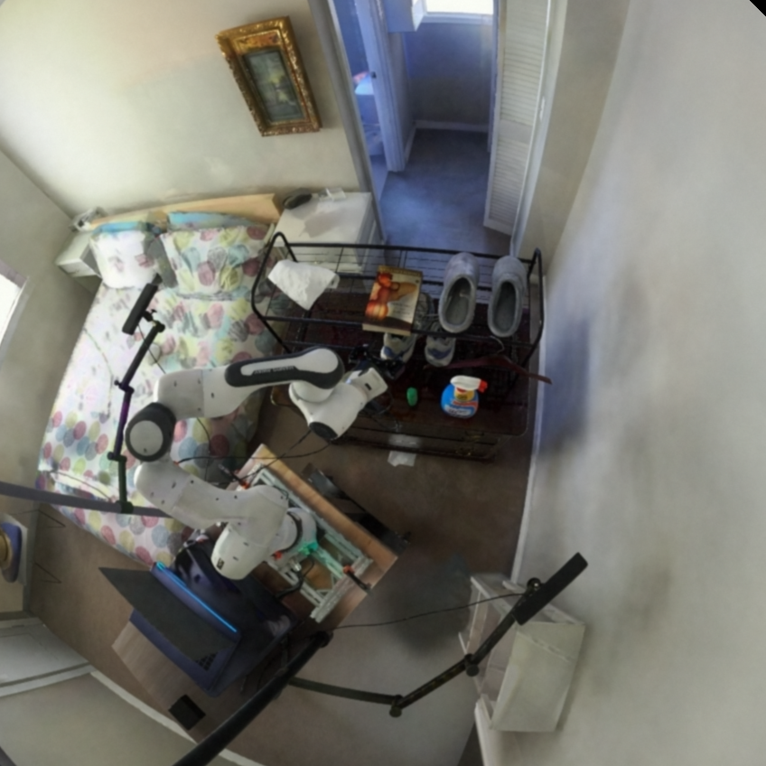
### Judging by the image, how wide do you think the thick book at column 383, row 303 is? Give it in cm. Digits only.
13.3

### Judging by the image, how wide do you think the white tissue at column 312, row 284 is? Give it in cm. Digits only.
12.0

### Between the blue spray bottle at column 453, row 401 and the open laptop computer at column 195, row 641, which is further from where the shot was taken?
blue spray bottle

